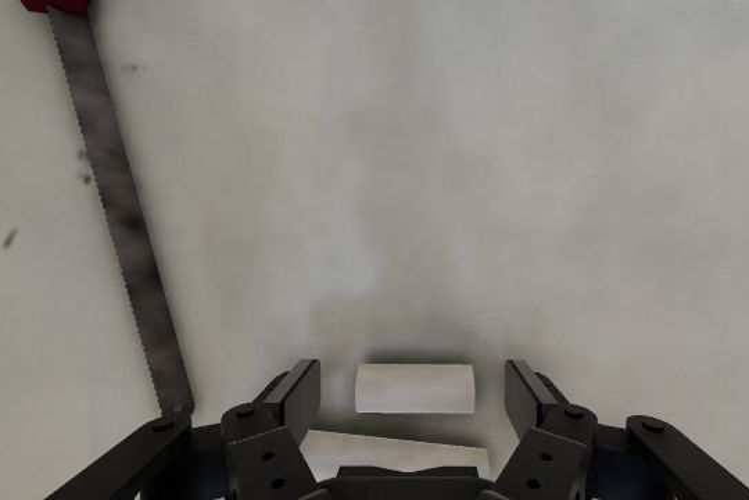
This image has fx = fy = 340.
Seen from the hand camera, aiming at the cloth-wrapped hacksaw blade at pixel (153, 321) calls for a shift up.
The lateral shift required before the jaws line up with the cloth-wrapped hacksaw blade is 0.112 metres left.
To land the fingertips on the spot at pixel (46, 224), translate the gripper 0.161 metres left, 0.064 metres up and 0.013 metres forward.
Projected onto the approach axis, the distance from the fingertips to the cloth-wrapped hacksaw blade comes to 0.007 metres.
